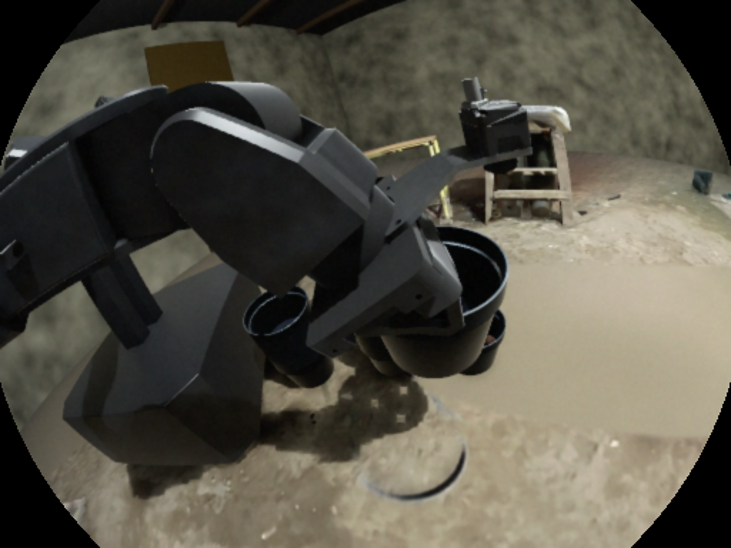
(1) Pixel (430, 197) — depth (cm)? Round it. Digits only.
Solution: 10
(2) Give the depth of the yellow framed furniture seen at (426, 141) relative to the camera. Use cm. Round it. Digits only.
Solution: 102
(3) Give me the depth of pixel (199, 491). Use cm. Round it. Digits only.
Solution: 35
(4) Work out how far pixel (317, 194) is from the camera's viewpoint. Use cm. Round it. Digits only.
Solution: 8
